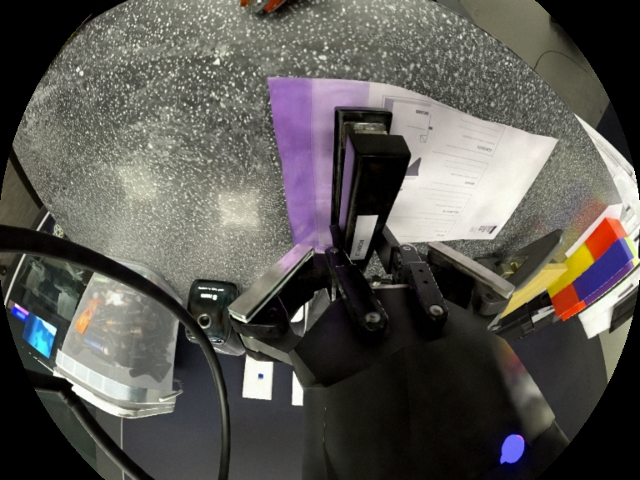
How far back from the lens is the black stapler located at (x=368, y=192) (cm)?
11.0 cm
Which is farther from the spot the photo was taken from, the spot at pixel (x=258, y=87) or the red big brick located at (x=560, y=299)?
the red big brick located at (x=560, y=299)
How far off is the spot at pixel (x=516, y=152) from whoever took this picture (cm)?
14.4 cm
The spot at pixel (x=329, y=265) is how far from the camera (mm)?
113 mm
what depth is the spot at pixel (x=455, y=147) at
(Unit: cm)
15.1 cm
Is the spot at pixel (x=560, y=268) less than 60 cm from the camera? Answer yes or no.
yes
